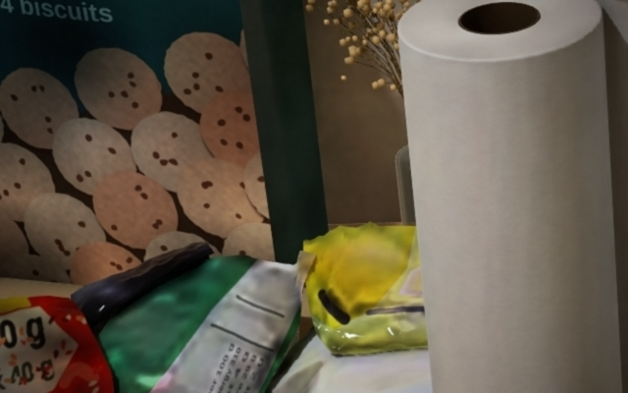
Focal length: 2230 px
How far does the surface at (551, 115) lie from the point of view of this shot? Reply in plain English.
The depth of the surface at (551, 115) is 109.1 cm.
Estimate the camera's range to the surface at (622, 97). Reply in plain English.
The surface at (622, 97) appears at a camera distance of 114.7 cm.
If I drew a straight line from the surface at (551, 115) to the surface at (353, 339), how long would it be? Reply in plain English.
Straight-line distance, the surface at (551, 115) to the surface at (353, 339): 27.0 cm.
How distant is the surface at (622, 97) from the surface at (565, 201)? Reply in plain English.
Straight-line distance, the surface at (565, 201) to the surface at (622, 97): 7.1 cm.
